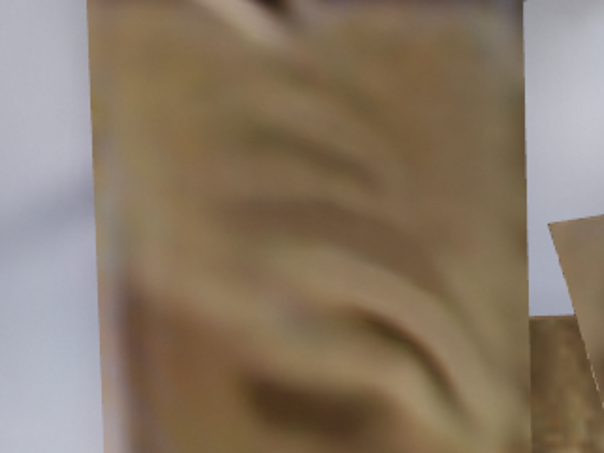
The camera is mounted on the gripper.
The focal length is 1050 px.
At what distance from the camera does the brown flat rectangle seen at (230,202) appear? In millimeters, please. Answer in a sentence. The brown flat rectangle seen at (230,202) is at a depth of 100 mm.
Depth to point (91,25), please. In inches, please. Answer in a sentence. Seen from the camera, point (91,25) lies at a depth of 3.7 in.
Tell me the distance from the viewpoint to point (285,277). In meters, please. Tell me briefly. The depth of point (285,277) is 0.103 m.
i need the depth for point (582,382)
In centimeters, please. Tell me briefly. Point (582,382) is at a depth of 10.9 cm.
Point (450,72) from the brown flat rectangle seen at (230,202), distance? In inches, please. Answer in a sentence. Measured in 3D, the distance from point (450,72) to the brown flat rectangle seen at (230,202) is 0.9 in.
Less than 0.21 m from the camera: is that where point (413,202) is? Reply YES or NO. YES
